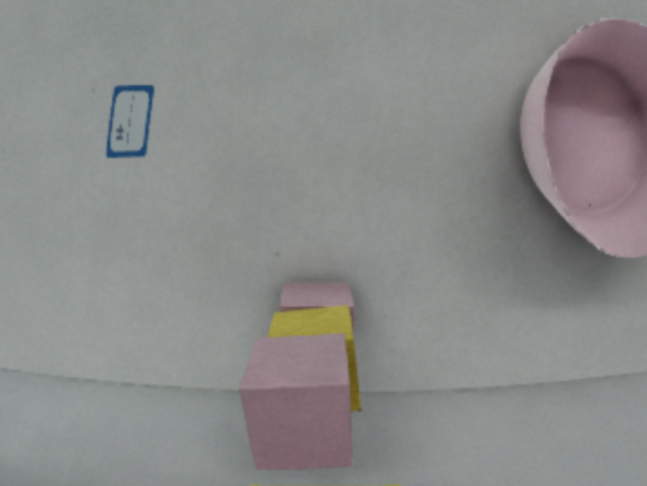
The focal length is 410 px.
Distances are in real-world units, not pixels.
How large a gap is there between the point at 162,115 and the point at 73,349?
158 mm

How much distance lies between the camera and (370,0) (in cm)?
18.5

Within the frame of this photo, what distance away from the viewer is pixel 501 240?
21.5 cm

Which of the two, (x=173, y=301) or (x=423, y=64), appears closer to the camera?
(x=423, y=64)

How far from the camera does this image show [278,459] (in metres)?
0.124

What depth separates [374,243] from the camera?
0.705ft

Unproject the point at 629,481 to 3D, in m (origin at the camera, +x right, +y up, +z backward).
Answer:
(0.157, -0.115, -0.143)

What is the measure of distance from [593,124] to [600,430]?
17.7 cm

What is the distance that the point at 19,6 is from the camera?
0.176 meters

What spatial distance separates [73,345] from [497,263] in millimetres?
265

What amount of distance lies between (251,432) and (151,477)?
8.5 cm

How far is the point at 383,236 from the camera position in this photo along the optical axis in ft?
0.702

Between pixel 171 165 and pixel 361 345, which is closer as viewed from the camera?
pixel 171 165

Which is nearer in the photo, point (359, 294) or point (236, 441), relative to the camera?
point (236, 441)

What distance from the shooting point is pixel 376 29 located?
0.189 meters

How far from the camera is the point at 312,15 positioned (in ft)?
0.614

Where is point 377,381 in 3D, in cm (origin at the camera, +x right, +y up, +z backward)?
(3.3, -8.2, -23.4)
